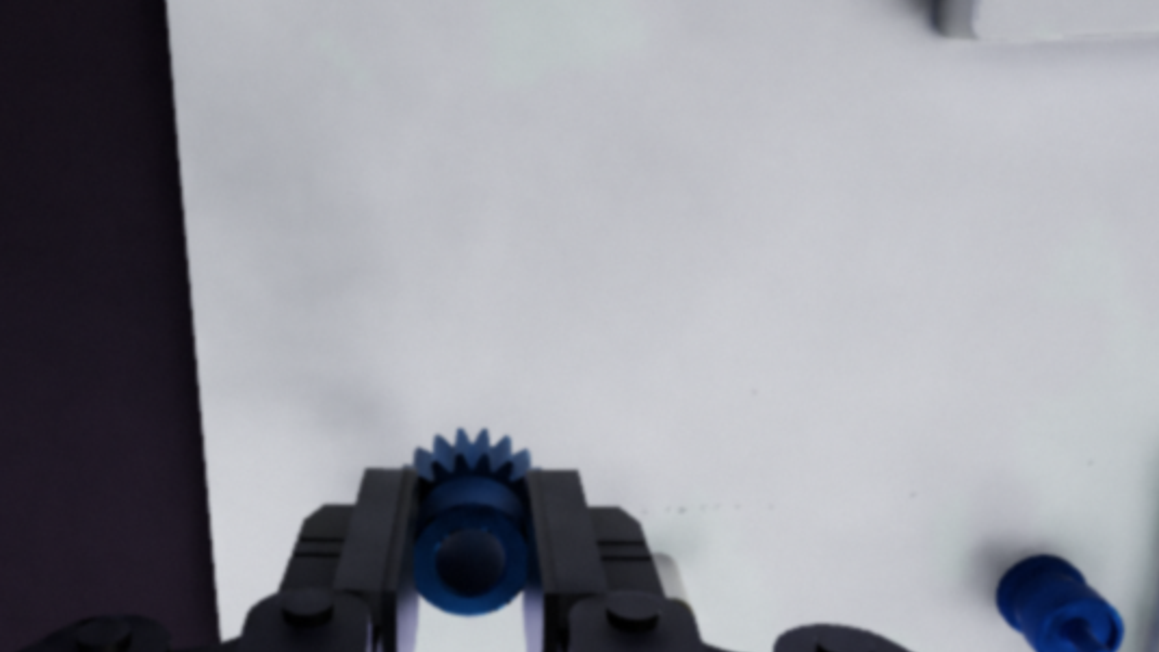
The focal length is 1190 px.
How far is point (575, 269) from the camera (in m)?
0.187
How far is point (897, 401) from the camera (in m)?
0.191
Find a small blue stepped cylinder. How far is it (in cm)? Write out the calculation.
Pixel: (1047, 620)
Edge pixels: (1030, 645), (1091, 587)
Span in the image = sqrt((1091 - 1030)**2 + (645 - 587)**2) = 84 px
True span ~ 1.3 cm
Distance = focal length * true span / span in the image = 1190 * 1.3 / 84 = 18.4 cm
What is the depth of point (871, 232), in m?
0.183
